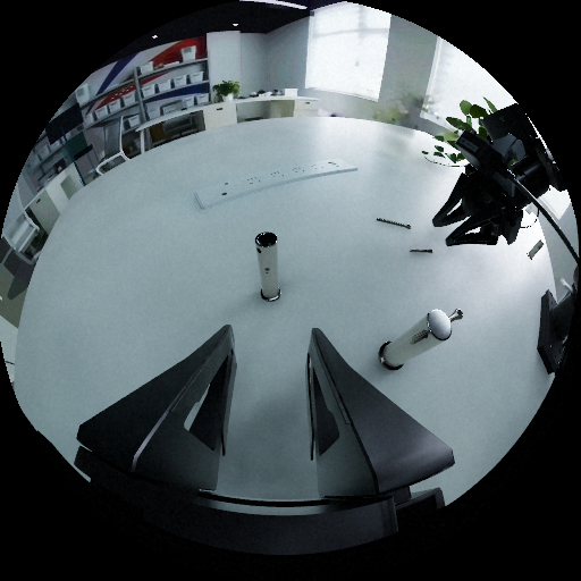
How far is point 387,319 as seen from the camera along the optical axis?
0.165 meters

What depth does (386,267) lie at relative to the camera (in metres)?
0.198

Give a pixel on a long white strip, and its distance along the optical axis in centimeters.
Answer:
[203,199], 25.1 centimeters

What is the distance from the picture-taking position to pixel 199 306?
16.6 cm

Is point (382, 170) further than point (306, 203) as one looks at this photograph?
Yes

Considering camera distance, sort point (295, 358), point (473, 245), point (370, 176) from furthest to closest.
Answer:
1. point (370, 176)
2. point (473, 245)
3. point (295, 358)

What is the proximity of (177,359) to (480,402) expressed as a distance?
0.285 metres

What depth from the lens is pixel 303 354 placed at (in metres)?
0.148

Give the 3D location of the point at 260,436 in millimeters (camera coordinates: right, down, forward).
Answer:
(-21, 100, 113)

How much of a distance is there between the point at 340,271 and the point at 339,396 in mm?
154

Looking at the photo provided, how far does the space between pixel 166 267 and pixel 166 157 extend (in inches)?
17.89

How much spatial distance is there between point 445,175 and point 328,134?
0.387 meters

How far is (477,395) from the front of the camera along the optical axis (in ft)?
0.391

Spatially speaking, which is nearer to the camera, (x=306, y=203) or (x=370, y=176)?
(x=306, y=203)

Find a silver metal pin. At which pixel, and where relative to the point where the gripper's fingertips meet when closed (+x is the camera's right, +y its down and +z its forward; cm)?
[264,258], offset (-0.6, -4.4, 2.8)

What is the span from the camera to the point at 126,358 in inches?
5.26

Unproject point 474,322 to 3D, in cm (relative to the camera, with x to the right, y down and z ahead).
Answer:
(21.1, 3.7, 16.2)

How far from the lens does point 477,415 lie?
0.108m

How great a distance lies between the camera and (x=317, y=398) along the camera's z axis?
0.081 metres
